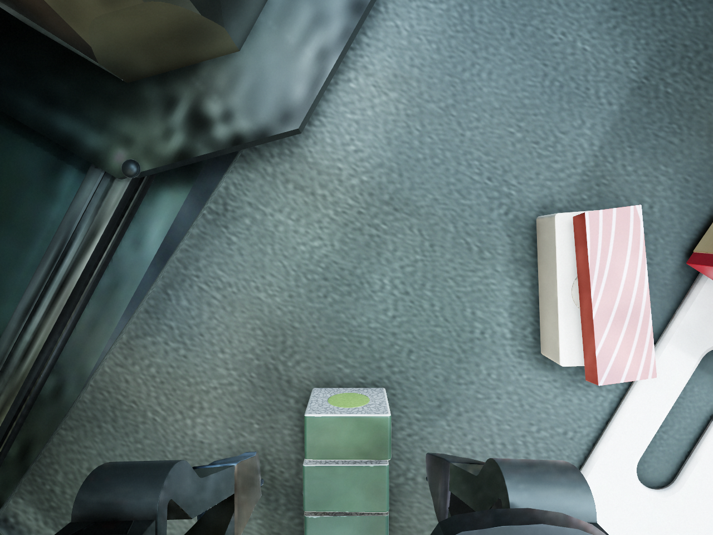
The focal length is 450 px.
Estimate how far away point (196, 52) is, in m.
0.191
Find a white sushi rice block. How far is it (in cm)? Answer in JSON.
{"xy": [551, 229], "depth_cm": 20.6}
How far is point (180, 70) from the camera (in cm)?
20.0
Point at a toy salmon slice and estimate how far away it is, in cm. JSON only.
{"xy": [611, 289], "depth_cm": 19.1}
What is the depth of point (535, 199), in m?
0.224
